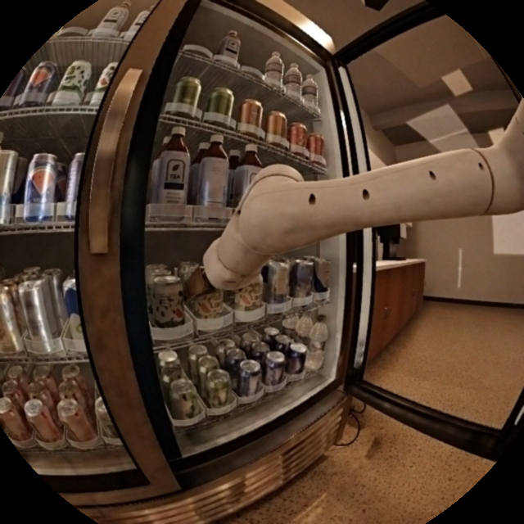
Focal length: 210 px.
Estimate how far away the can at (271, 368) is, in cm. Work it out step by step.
Actual span ≈ 6.2 cm
Opposite edges: (262, 367), (284, 370)
Span in pixels = √((284 - 262)² + (370 - 367)²) = 22 px
Distance from the camera = focal length · actual span / span in pixels = 210 · 6.2 / 22 = 59.2 cm
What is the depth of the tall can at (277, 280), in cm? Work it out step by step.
Actual span ≈ 11.0 cm
Opposite edges: (276, 303), (279, 262)
Span in pixels = √((279 - 276)² + (303 - 262)²) = 41 px
Distance from the camera = focal length · actual span / span in pixels = 210 · 11.0 / 41 = 56.3 cm
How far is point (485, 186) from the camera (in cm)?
13.2
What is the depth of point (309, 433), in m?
0.530
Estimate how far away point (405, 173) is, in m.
0.170
